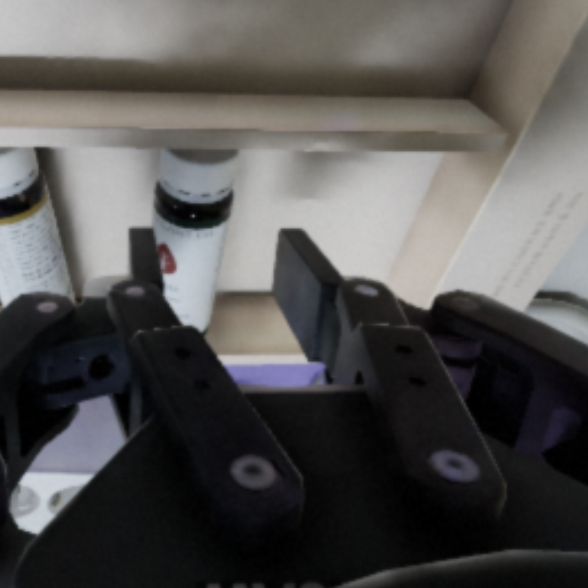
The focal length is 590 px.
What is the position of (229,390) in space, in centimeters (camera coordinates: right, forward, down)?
(-1.1, 9.1, 1.4)

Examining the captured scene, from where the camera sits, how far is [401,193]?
21.1 centimetres

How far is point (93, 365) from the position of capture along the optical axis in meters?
0.120

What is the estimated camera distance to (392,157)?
0.198 metres

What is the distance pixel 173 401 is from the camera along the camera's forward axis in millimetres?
87

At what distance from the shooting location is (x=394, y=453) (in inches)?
3.53

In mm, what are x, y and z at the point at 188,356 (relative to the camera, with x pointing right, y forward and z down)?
(-19, 99, 10)

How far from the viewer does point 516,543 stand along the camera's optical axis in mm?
85

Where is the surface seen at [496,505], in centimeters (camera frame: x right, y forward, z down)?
(2.1, 8.2, 2.4)

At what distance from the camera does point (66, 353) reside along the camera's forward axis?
112mm

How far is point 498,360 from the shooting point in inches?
5.65

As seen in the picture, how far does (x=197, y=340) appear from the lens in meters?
0.102
